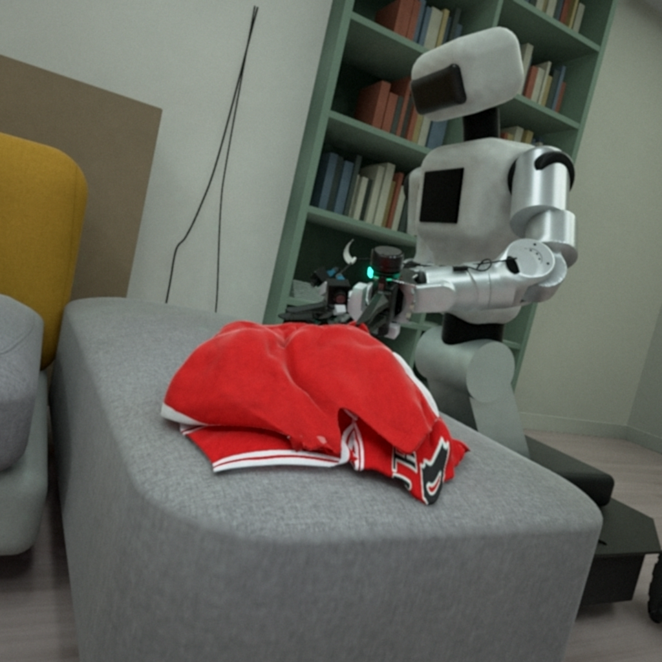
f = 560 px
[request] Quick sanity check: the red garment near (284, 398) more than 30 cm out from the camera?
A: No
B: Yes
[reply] B: Yes
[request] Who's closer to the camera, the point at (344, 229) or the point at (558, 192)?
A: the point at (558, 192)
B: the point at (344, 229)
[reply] A: the point at (558, 192)
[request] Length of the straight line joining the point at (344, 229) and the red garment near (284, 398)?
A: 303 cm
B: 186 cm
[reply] B: 186 cm
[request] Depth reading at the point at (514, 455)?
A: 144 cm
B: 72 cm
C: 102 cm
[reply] B: 72 cm
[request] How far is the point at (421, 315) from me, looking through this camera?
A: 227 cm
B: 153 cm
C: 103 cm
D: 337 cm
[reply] A: 227 cm
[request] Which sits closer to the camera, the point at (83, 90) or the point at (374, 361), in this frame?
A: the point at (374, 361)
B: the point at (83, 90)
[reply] A: the point at (374, 361)
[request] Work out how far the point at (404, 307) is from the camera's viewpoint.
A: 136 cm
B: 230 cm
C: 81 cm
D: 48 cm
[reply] C: 81 cm
